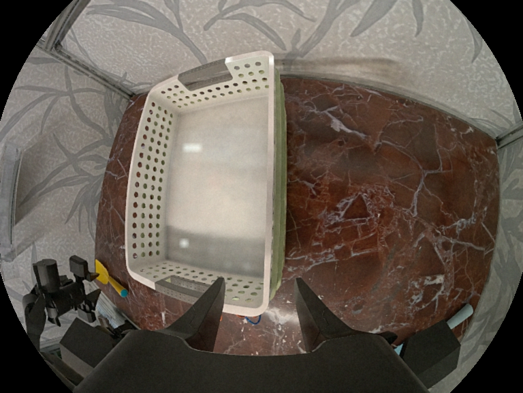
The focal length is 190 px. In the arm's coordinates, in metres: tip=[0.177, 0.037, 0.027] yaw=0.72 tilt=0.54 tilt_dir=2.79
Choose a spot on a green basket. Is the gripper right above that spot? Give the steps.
Green basket: pixel (276, 248)
Going straight down, the gripper lands at: (269, 272)
Gap right in the image ≈ -0.001 m
Gap up in the image ≈ 0.017 m
Image right, in the arm's axes = (cos(yaw), sin(yaw)) = (cos(0.72), sin(0.72)) = (0.752, 0.659)
Image up, in the arm's axes = (-sin(yaw), cos(yaw)) = (-0.659, 0.752)
Move = gap right × image right + gap up × image up = -0.001 × (0.752, 0.659) + 0.017 × (-0.659, 0.752) = (-0.012, 0.012) m
Target = tip + move = (0.177, 0.037) + (-0.012, 0.012) = (0.165, 0.049) m
Length of the move = √((-0.012)² + 0.012²) = 0.017 m
Lined up (within 0.02 m)? 0.017 < 0.02, so yes
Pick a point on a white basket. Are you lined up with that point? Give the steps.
White basket: pixel (239, 173)
Going straight down, the gripper lands at: (269, 272)
Gap right in the image ≈ -0.063 m
Gap up in the image ≈ 0.109 m
Image right, in the arm's axes = (cos(yaw), sin(yaw)) = (cos(0.72), sin(0.72)) = (0.752, 0.659)
Image up, in the arm's axes = (-sin(yaw), cos(yaw)) = (-0.659, 0.752)
Move = gap right × image right + gap up × image up = -0.063 × (0.752, 0.659) + 0.109 × (-0.659, 0.752) = (-0.119, 0.040) m
Target = tip + move = (0.177, 0.037) + (-0.119, 0.040) = (0.058, 0.077) m
Length of the move = √((-0.119)² + 0.040²) = 0.126 m
Lined up (within 0.02 m)? 0.126 ≥ 0.02, so no
